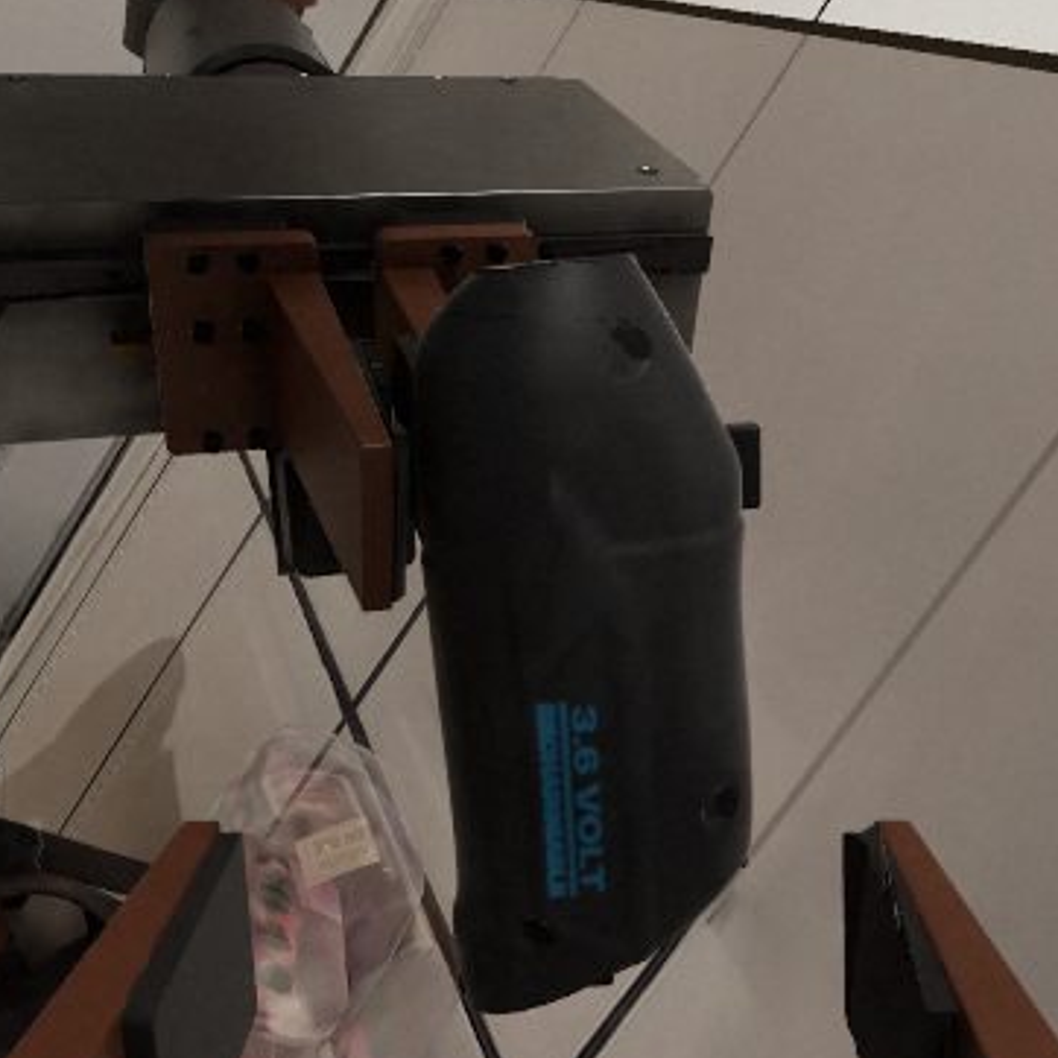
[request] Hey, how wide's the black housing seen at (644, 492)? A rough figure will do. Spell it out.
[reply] four centimetres
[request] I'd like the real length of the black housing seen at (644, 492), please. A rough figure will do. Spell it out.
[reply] ten centimetres
